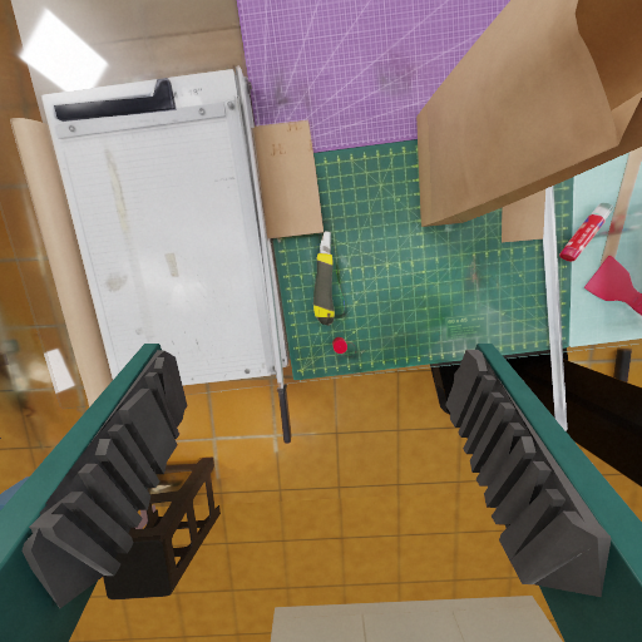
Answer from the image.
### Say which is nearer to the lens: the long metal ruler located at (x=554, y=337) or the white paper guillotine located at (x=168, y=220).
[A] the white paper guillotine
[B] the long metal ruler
[A]

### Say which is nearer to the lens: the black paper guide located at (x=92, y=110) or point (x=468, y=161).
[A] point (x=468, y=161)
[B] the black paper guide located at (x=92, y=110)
[A]

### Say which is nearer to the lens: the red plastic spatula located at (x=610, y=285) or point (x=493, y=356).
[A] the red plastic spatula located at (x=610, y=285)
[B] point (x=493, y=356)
[B]

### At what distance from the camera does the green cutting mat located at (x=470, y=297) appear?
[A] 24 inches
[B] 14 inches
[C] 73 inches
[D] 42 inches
[A]

